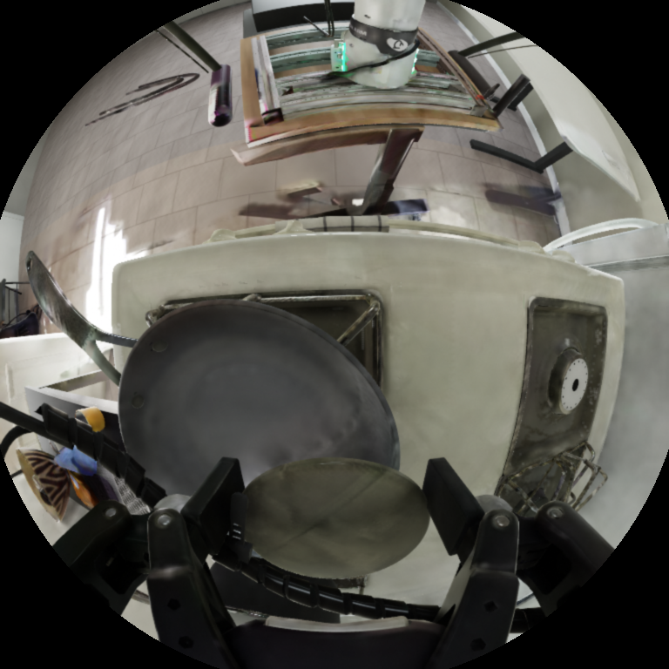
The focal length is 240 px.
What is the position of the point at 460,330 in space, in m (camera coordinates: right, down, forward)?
(0.117, -0.004, 0.206)

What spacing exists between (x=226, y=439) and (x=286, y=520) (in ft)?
0.377

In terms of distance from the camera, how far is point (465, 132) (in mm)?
1023

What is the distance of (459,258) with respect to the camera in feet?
0.626

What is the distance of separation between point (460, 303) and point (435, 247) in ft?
0.186

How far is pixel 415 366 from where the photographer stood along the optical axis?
208 millimetres

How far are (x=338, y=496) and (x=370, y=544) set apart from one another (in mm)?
36

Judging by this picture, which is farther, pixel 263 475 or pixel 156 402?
pixel 156 402

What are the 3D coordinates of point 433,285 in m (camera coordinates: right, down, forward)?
(0.087, -0.044, 0.201)

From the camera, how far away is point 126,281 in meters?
0.188

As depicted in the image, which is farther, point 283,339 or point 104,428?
point 104,428

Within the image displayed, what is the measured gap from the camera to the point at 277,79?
29.8cm

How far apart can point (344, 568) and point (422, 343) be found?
18.1 cm

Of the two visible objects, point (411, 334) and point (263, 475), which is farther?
point (411, 334)

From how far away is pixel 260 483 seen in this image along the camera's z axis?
0.077 metres

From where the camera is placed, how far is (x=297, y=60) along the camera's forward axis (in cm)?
30.2

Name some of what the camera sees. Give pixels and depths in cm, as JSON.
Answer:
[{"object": "burner grate", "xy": [363, 318], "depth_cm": 16.9}, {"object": "oven door handle", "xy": [450, 228], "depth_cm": 32.2}]

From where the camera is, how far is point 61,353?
2.239ft
